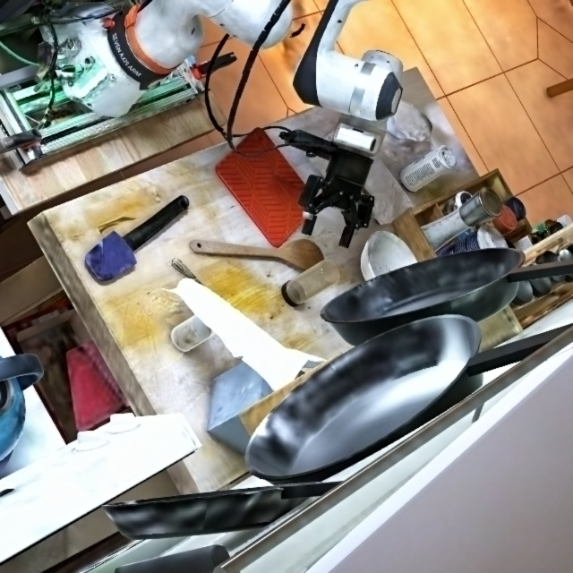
(1) Check: the glass @ x=314, y=275 nearer than 160 cm to camera? (yes/no)
Solution: no
(2) Compute the depth of the white cloth @ x=208, y=307 in camera coordinates. No need to be exact.
Solution: 321 cm, roughly.
(3) how far point x=512, y=281 from the white cloth @ x=208, y=307
No need to be exact.
Solution: The distance is about 88 cm.
(4) Looking at this photo, what's the depth of the wooden spoon @ x=292, y=252? No need to be exact.
Solution: I'd estimate 358 cm.
(5) how far point x=468, y=394 from the wooden spoon @ x=292, y=252
No need to be exact.
Solution: Approximately 159 cm.
(6) What's the 3D distance the glass @ x=314, y=275 to point x=388, y=429? No need to be exact.
Solution: Straight line: 137 cm.
(7) quick q: point x=388, y=429 under 380 cm from the cam? (yes/no)
Solution: yes
